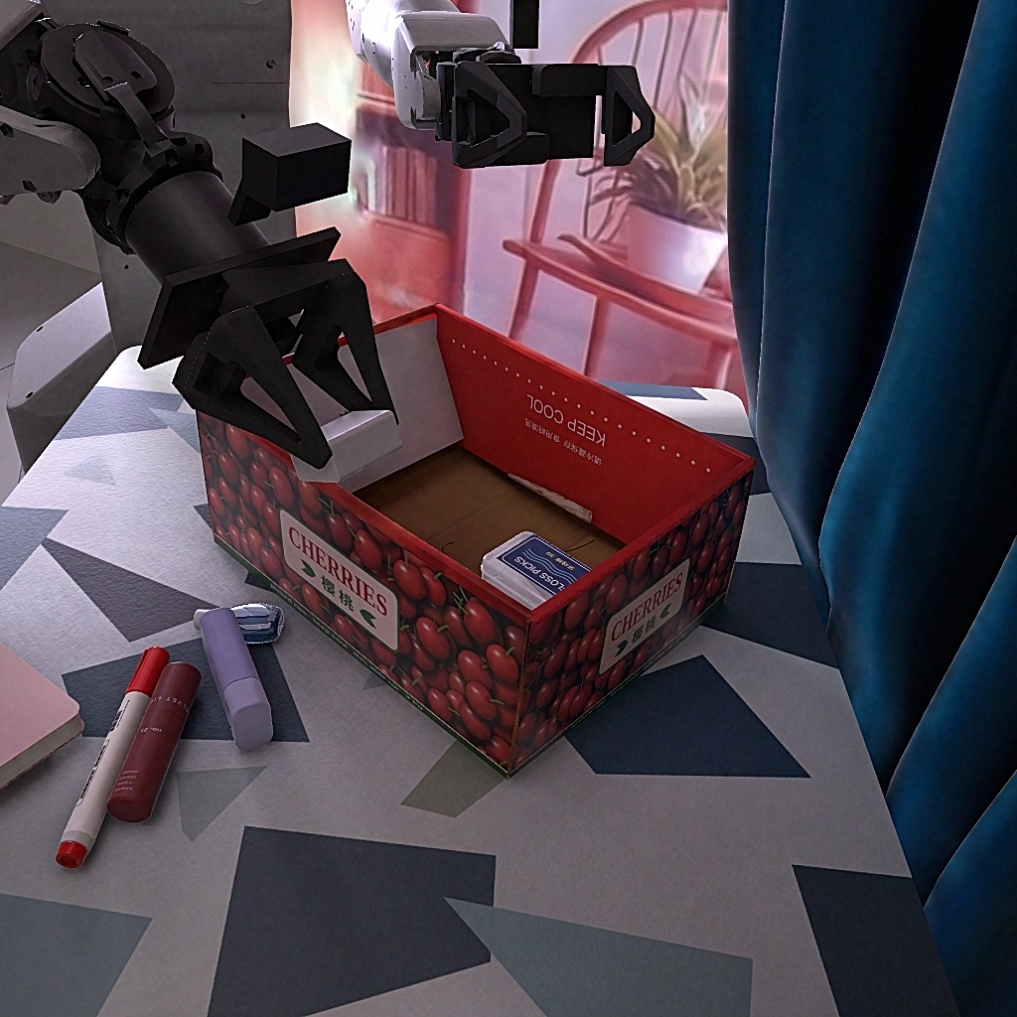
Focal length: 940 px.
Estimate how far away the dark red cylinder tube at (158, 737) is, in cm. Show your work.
Actual size ≈ 9.6 cm
Edges: (123, 821), (189, 664)
Size in pixels = √((189 − 123)² + (821 − 664)²) = 170 px
Depth = focal length × actual size / size in pixels = 940 × 9.6 / 170 = 53.1 cm
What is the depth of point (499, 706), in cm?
49.6
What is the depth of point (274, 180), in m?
0.39
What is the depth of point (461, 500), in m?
0.72
